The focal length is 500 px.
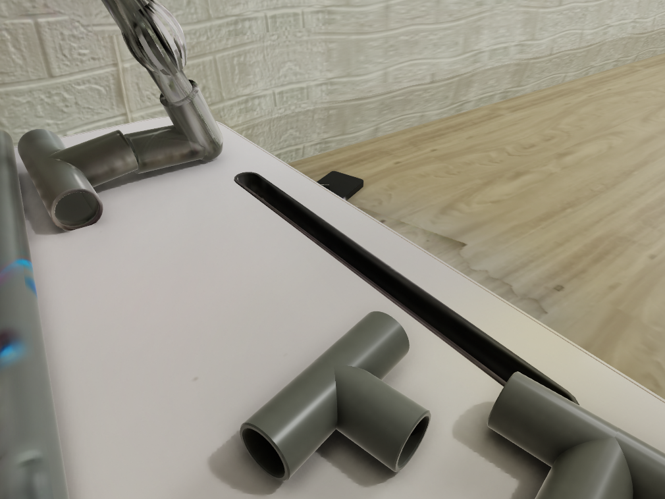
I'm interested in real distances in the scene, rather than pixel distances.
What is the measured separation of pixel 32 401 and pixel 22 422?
1.1 cm

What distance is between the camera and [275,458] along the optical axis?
19.7 centimetres

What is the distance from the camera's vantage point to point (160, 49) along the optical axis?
32.6cm

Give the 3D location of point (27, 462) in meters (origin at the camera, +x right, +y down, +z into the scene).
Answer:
(-0.106, 0.074, 0.174)

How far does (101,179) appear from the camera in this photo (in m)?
0.356

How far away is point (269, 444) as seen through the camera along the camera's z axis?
20.0cm

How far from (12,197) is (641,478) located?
367 mm

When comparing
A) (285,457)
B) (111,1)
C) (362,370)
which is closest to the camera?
(285,457)

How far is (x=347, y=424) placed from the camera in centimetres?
19.4

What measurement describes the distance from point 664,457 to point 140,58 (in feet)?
1.157

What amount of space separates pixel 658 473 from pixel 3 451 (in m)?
0.230

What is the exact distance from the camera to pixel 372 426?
0.188m

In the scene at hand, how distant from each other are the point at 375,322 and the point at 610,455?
0.335 ft

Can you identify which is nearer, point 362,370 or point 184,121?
point 362,370

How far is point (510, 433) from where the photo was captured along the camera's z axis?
199mm

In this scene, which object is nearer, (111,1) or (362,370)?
(362,370)

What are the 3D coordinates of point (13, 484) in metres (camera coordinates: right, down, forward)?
(-0.106, 0.079, 0.167)

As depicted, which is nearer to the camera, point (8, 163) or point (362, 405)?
point (362, 405)

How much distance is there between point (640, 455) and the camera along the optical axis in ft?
0.582

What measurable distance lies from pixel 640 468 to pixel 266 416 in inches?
5.27

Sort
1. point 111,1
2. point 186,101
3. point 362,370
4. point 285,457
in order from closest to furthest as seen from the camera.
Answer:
point 285,457 → point 362,370 → point 111,1 → point 186,101

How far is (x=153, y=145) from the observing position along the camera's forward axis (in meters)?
0.373

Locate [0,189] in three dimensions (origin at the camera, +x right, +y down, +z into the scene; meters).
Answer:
(-0.217, -0.039, 0.327)
